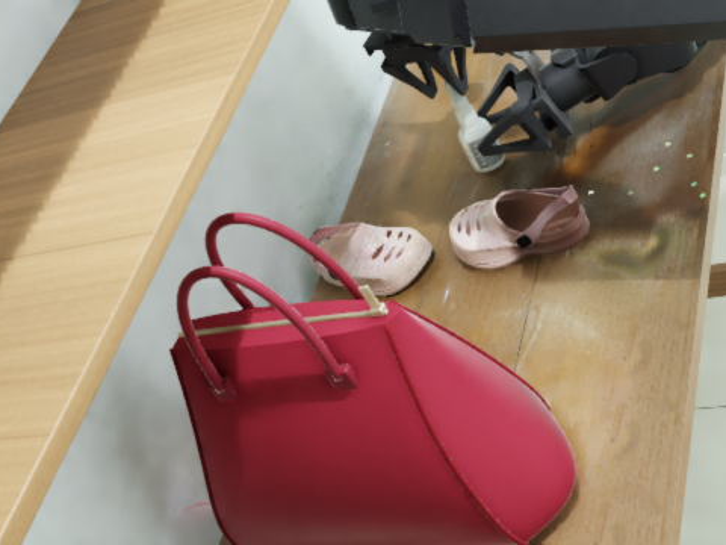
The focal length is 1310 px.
Give me the range from the camera to the red handbag at (468, 468). In m, please. Just the number.
1.1
Which is farther away in this picture, the spot at (440, 32) or the spot at (442, 285)?
spot at (442, 285)
How far is the spot at (619, 344) from the pink foam clog at (501, 224), in m? Just the number.
0.2
